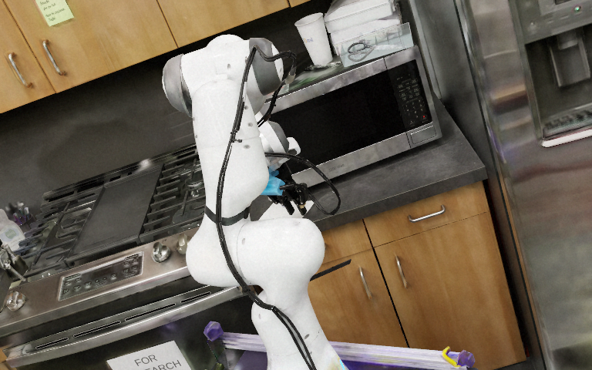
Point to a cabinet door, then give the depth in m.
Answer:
(466, 290), 1.872 m

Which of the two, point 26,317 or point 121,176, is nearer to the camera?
point 26,317

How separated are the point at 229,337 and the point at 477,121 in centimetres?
80.1

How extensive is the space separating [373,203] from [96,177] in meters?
1.100

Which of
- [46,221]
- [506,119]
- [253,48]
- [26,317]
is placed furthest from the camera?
[46,221]

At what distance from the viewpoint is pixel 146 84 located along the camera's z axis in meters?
2.144

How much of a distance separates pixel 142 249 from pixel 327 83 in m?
0.693

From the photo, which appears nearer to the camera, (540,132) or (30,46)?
(540,132)

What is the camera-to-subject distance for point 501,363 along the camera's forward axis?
2011mm

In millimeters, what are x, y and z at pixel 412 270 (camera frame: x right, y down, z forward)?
(340, 250, 1829)

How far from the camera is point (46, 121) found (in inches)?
86.38

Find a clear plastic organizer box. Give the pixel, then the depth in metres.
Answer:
(401,37), 1.710 metres

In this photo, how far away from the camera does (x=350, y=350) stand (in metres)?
1.244

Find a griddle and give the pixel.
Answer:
(126, 224)

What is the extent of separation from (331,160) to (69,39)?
822mm

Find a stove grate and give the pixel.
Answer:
[31,237]

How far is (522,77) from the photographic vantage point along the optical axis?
1.336 m

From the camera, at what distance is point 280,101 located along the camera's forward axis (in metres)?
1.714

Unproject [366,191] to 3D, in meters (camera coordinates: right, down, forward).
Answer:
(0.197, 0.018, 1.746)

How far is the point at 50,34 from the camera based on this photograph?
1768mm

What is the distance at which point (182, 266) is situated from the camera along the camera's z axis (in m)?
1.659
